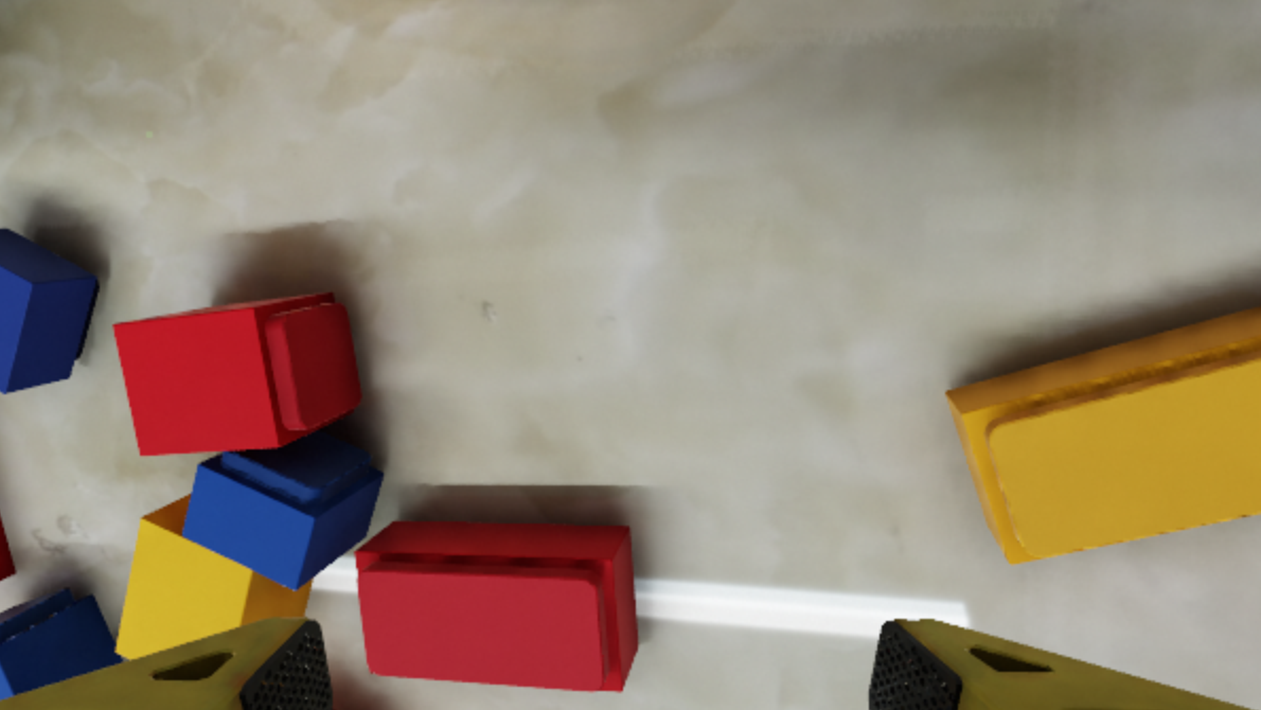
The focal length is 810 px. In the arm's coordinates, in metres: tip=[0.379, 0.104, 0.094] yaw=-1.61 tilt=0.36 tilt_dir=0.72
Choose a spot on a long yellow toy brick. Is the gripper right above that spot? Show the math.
Long yellow toy brick: pixel (1177, 456)
Going straight down, the gripper lands at: (707, 420)
Error right in the image ≈ 0.086 m
Error up in the image ≈ 0.005 m, ignoring height (the point only appears below the landing spot because of the viewpoint)
Image right, in the arm's axes = (cos(yaw), sin(yaw)) = (cos(-1.61), sin(-1.61)) = (-0.039, -0.999)
Image up, in the arm's axes = (-sin(yaw), cos(yaw)) = (0.999, -0.039)
Move = error right × image right + error up × image up = 0.086 × (-0.039, -0.999) + 0.005 × (0.999, -0.039) = (0.002, -0.086) m
Goal = tip + move = (0.379, 0.104) + (0.002, -0.086) = (0.381, 0.018) m
Length of the move = √(0.002² + (-0.086)²) = 0.086 m
Lined up (within 0.02 m)? 0.086 ≥ 0.02, so no
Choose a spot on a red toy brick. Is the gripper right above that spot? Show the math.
Red toy brick: pixel (454, 588)
Going straight down, the gripper lands at: (707, 420)
Error right in the image ≈ -0.053 m
Error up in the image ≈ -0.036 m
Image right, in the arm's axes = (cos(yaw), sin(yaw)) = (cos(-1.61), sin(-1.61)) = (-0.039, -0.999)
Image up, in the arm's axes = (-sin(yaw), cos(yaw)) = (0.999, -0.039)
Move = error right × image right + error up × image up = -0.053 × (-0.039, -0.999) + (-0.036) × (0.999, -0.039) = (-0.034, 0.054) m
Goal = tip + move = (0.379, 0.104) + (-0.034, 0.054) = (0.345, 0.158) m
Length of the move = √((-0.034)² + 0.054²) = 0.064 m
Lined up (within 0.02 m)? 0.064 ≥ 0.02, so no
